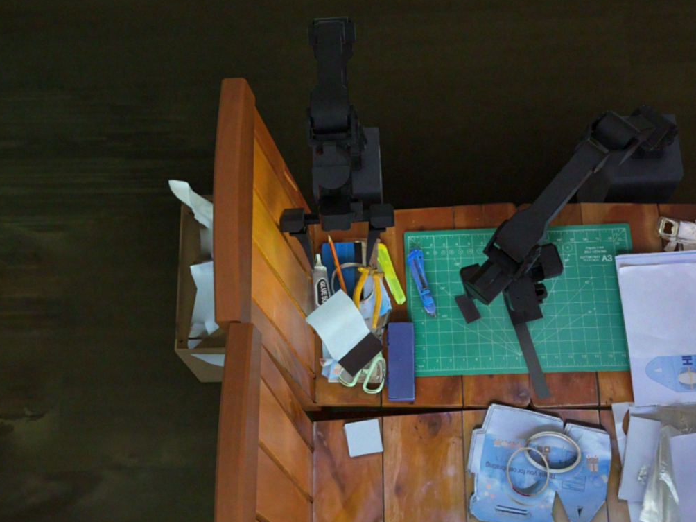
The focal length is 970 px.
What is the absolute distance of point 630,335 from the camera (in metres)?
1.86

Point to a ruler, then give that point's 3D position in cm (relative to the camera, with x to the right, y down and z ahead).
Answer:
(527, 346), at (34.6, 16.6, 187.6)

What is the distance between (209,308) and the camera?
208.3 cm

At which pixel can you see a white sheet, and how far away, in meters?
(619, 410), 1.825 meters

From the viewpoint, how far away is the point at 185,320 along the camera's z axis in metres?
2.09

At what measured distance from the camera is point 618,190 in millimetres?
2059

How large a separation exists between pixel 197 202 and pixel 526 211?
773 millimetres

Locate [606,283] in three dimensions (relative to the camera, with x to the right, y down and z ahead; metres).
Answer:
(0.507, 0.044, 1.914)

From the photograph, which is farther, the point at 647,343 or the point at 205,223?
the point at 205,223

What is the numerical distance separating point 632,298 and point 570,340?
0.15 meters

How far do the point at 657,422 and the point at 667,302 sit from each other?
0.773 feet

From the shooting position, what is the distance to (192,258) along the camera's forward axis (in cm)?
214.3

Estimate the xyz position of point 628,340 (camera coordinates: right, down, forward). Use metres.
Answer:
(0.535, 0.151, 1.858)

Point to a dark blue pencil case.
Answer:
[399,344]

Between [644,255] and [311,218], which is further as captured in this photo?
[644,255]

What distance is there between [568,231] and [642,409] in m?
0.38

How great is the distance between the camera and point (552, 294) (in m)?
1.91

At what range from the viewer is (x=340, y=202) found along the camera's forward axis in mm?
1539

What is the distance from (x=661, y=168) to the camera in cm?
199.7

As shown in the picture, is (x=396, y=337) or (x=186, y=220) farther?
(x=186, y=220)
